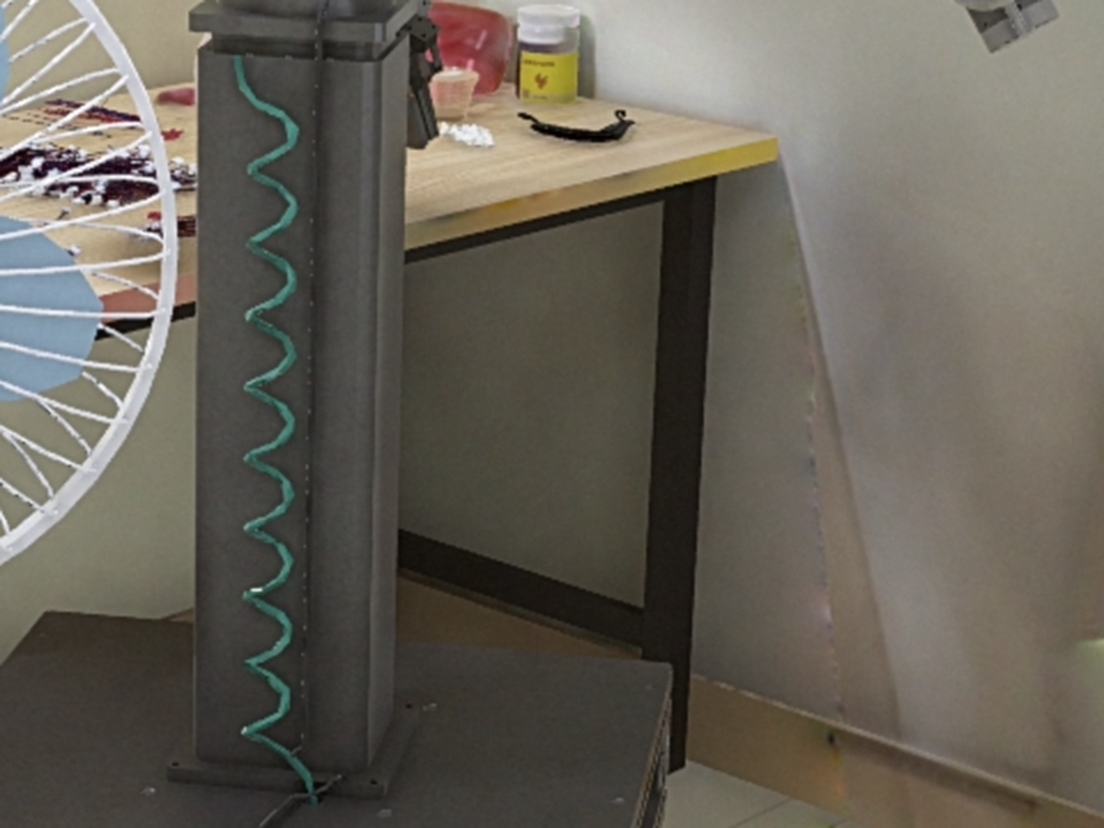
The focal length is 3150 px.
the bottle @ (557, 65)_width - 0.07 m
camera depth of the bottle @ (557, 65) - 3.50 m
